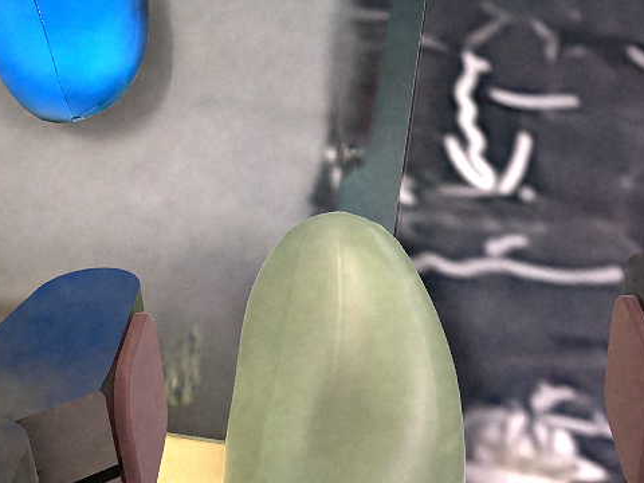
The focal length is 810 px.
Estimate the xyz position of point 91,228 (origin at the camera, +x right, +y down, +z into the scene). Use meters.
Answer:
(-0.104, -0.006, 0.369)

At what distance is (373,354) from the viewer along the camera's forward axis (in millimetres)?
265

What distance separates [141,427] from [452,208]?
0.623 feet

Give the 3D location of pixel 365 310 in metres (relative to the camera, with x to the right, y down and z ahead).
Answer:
(0.015, 0.023, 0.270)

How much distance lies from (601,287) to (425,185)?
0.252 ft

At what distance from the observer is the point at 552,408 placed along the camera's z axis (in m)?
0.296

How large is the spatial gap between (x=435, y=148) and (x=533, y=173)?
39 mm

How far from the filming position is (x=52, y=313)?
0.506 feet

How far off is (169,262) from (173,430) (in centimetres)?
7.3

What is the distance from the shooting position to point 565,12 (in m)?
0.321

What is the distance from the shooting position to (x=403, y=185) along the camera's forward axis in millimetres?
312

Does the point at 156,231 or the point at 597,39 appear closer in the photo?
the point at 597,39

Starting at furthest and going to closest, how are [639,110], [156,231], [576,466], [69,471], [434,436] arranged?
1. [156,231]
2. [639,110]
3. [576,466]
4. [434,436]
5. [69,471]

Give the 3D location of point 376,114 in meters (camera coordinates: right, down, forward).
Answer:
(0.025, -0.058, 0.372)

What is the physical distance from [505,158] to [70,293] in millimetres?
198

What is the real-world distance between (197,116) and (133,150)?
0.110 ft

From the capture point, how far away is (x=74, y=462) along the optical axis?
13.2cm

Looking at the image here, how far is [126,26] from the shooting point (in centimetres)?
35.5

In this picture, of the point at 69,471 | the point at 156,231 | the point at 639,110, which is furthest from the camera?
the point at 156,231

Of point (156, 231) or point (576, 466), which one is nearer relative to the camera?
point (576, 466)

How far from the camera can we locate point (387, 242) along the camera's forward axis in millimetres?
278

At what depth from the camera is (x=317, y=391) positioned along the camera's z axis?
0.266 meters

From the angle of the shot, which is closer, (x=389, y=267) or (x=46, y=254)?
(x=389, y=267)
